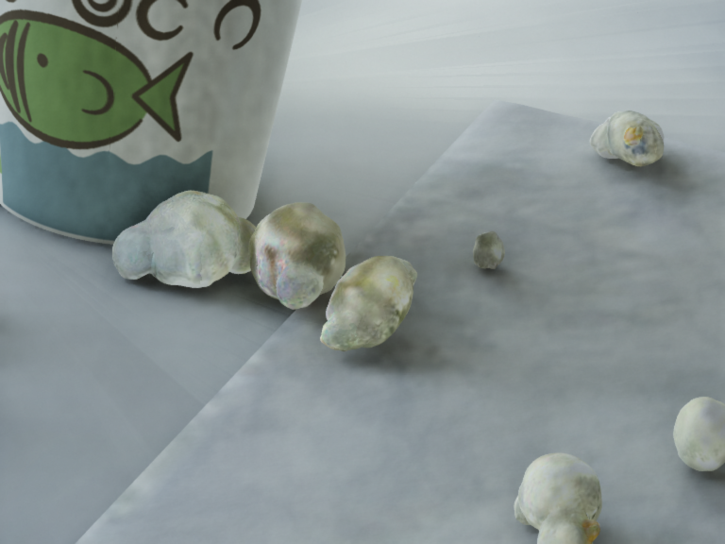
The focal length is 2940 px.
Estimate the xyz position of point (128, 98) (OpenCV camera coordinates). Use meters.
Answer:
(-0.048, -0.035, 0.600)

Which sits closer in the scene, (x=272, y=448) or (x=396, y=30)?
(x=272, y=448)

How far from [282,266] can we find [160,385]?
4.2 centimetres

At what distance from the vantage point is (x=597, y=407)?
57.5 centimetres

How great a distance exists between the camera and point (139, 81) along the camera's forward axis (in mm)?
598

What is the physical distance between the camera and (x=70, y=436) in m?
0.55

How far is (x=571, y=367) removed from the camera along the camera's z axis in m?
0.59

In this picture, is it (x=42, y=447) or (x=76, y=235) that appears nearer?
(x=42, y=447)

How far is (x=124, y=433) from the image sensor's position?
54.9 cm

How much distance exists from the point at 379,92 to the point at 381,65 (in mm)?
17

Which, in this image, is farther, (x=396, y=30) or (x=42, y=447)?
(x=396, y=30)

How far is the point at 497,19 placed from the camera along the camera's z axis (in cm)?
76.8

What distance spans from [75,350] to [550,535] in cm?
11.3

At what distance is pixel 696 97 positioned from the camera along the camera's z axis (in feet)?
2.41

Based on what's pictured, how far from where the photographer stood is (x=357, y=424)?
557 mm

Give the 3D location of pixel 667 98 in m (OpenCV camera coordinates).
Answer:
(0.076, -0.043, 0.731)

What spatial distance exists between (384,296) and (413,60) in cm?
16.7
